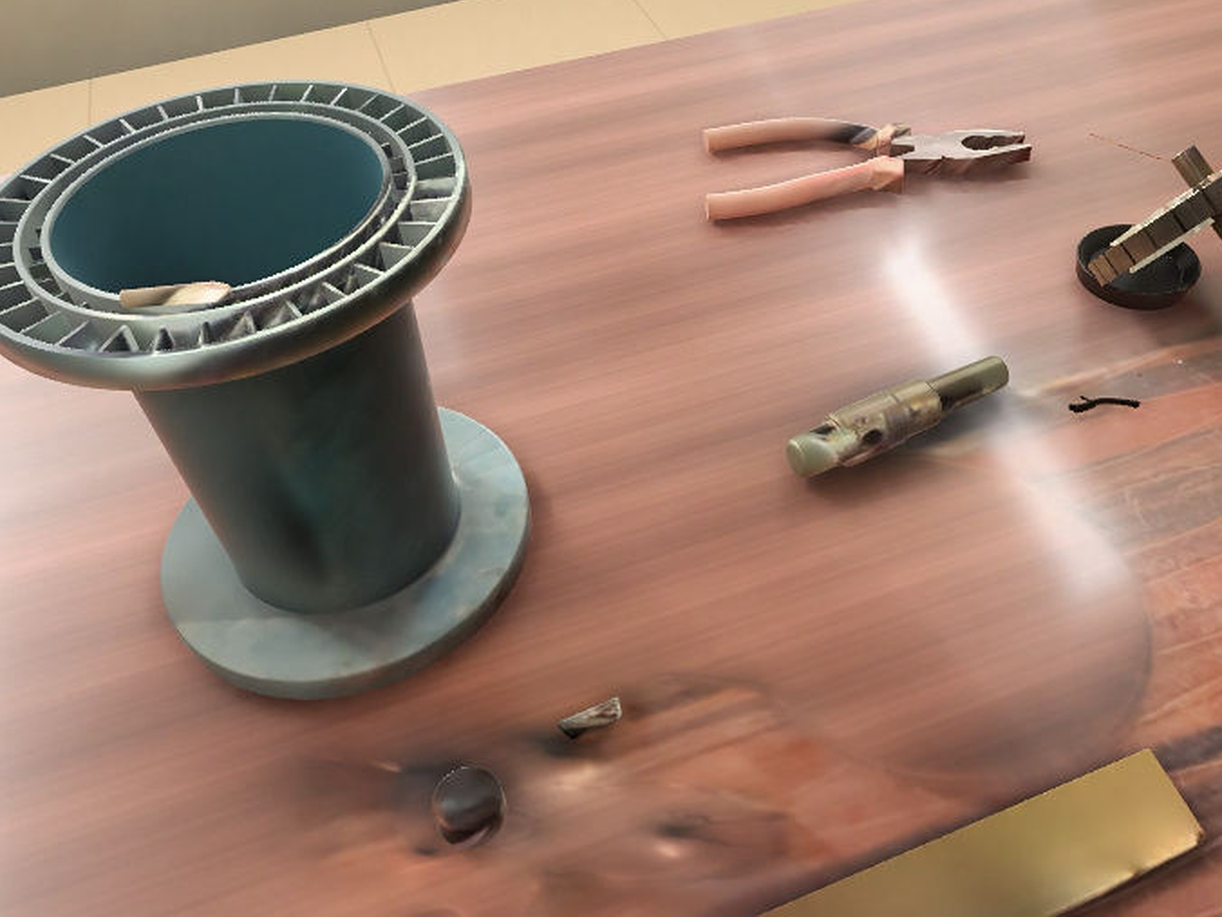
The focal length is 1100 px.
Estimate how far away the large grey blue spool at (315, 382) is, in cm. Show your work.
Actual span ~ 22.9 cm
Opposite edges: (135, 108), (478, 631)
Apparent span = sqrt((478 - 135)**2 + (631 - 108)**2) = 625 px
Depth = focal length * actual span / apparent span = 1100 * 22.9 / 625 = 40.3 cm
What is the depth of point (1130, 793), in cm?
37.2
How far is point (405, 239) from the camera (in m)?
0.343
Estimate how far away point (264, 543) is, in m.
0.397
